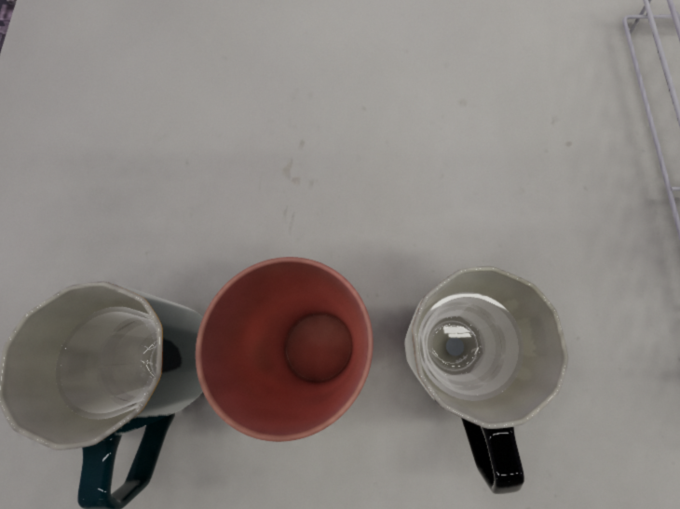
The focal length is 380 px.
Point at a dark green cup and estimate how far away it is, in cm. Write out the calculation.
Pixel: (18, 381)
Edges: (9, 335), (169, 427)
Size in pixels = sqrt((169 - 9)^2 + (427 - 335)^2) = 185 px
True size: about 10.9 cm
Distance from the camera = focal length * true size / size in pixels = 380 * 10.9 / 185 = 22.4 cm
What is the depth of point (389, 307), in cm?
32.2
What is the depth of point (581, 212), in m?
0.349
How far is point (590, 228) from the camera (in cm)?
34.4
